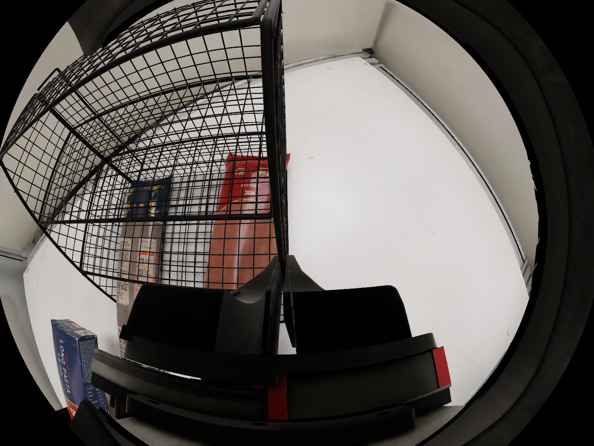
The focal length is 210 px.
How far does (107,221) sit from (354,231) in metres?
0.257

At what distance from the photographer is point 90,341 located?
12.2cm

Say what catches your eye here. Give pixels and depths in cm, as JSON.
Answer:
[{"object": "black wire basket", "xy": [278, 159], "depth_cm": 8.5}]

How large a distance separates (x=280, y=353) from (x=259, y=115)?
34.7 cm

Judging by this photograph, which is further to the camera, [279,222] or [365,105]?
[365,105]

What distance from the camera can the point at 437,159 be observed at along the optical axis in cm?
30.1

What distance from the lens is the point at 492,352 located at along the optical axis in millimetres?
208

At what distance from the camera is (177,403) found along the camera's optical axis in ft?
0.080

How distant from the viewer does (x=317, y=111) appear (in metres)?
0.317

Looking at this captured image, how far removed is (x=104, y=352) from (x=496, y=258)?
1.524 ft

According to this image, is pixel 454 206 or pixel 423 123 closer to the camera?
pixel 454 206

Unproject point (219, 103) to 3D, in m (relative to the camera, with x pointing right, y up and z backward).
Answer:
(-0.139, 0.215, -0.321)

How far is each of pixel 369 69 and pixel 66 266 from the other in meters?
0.764

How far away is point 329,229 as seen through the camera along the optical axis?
26.3 centimetres

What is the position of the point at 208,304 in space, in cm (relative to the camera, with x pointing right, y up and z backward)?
(-1.6, -1.4, -3.3)

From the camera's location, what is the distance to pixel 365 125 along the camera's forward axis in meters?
0.312

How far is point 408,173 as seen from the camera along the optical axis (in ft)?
0.951

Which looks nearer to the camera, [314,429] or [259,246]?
[314,429]
